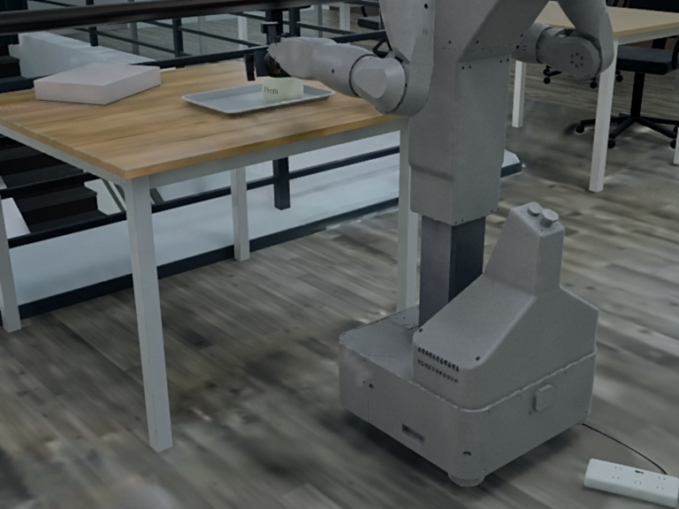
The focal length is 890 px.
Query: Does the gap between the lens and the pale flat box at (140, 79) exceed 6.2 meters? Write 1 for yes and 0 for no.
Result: 0
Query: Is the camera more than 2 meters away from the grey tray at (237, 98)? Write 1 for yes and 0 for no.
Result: 1
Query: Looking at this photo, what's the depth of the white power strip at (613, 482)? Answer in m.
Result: Approximately 2.13 meters.
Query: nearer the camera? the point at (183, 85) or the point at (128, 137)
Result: The point at (128, 137).
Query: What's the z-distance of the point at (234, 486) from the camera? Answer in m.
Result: Approximately 2.17 meters.
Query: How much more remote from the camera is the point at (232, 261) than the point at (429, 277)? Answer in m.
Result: Approximately 1.24 meters.
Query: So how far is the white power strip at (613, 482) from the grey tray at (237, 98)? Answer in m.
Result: Approximately 1.50 meters.
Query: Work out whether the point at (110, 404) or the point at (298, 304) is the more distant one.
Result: The point at (298, 304).
